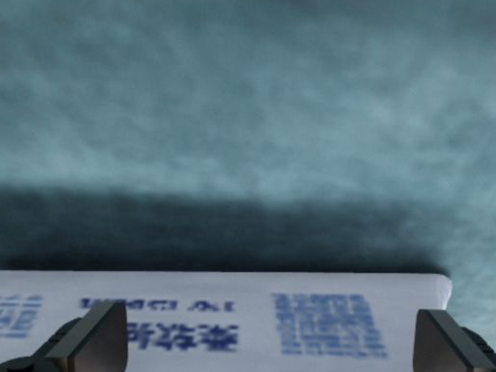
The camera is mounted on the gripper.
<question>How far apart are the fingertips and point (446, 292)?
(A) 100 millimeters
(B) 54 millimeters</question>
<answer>A</answer>
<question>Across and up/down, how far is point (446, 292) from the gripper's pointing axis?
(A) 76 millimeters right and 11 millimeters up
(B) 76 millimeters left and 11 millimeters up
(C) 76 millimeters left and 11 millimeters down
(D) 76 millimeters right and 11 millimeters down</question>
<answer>D</answer>
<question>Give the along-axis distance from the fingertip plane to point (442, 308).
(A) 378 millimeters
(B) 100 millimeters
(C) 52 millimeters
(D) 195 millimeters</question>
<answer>C</answer>
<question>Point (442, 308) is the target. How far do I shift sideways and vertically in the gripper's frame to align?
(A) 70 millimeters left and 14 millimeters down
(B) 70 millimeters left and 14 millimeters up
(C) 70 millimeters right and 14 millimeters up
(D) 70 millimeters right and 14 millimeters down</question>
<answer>D</answer>
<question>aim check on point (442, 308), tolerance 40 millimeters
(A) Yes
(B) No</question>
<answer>B</answer>
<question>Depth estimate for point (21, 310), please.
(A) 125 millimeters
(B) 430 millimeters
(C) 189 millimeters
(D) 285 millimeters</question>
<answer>C</answer>
